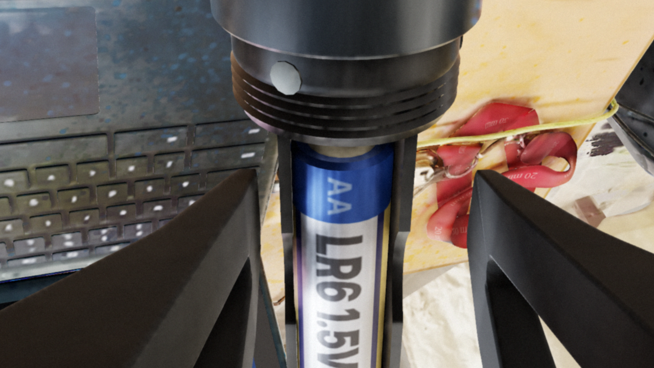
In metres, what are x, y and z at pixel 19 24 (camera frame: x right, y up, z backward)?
(-0.121, 0.063, -0.295)

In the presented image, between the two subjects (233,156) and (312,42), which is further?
(233,156)

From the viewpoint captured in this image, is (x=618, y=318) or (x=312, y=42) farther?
(x=312, y=42)

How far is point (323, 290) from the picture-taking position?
109 millimetres

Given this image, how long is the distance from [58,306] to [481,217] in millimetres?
66

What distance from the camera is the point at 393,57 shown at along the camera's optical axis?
8.8 cm

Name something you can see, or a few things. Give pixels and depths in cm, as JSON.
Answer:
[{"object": "cable", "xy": [607, 115], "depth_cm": 51.0}]

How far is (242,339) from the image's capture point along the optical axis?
102 millimetres

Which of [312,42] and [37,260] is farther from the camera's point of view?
[37,260]

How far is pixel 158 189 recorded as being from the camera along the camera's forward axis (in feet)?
1.330

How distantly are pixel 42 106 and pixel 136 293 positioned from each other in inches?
11.57

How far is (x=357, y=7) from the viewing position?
0.081m

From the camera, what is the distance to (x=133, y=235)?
1.417 feet

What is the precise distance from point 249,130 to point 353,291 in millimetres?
288

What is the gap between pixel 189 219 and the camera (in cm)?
8.6

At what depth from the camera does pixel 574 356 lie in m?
0.073

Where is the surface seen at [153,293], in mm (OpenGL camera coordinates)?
(-15, -9, -64)

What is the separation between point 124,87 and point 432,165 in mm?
220
